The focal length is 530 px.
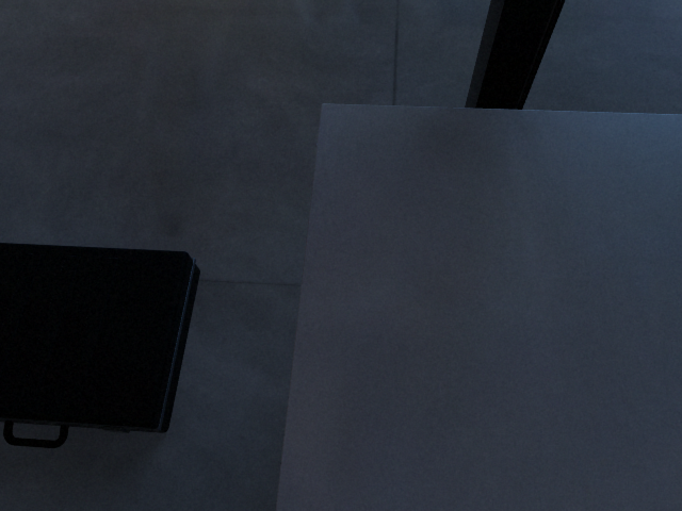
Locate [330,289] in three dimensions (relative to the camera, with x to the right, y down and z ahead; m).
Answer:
(-0.009, 0.030, 0.476)

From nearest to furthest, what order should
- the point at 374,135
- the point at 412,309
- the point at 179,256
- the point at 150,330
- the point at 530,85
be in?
the point at 412,309
the point at 374,135
the point at 530,85
the point at 150,330
the point at 179,256

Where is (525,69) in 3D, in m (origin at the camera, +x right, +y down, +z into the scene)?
(0.228, -0.229, 0.646)

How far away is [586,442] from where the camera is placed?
0.411m

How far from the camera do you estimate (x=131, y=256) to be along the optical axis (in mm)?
1204

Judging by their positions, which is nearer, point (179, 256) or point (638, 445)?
point (638, 445)

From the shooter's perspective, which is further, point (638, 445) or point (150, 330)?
point (150, 330)

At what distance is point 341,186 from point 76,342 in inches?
33.84

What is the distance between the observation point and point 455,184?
1.694 ft

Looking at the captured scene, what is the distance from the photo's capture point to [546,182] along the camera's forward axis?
513 mm

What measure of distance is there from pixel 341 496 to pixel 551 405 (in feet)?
0.599

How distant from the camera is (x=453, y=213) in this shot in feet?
1.650

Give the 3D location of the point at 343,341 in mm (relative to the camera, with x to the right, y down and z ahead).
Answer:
(2, 74, 455)

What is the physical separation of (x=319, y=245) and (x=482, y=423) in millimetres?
210

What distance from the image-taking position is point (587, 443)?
1.348 ft

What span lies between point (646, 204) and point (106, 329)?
1.035 meters

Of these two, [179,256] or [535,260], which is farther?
[179,256]

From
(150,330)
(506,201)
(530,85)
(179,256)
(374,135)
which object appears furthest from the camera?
(179,256)

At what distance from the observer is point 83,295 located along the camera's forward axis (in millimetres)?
1168

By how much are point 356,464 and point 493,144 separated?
13.20 inches

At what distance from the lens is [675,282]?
1.520ft

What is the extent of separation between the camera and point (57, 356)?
111.2cm

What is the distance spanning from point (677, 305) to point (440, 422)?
0.765 ft
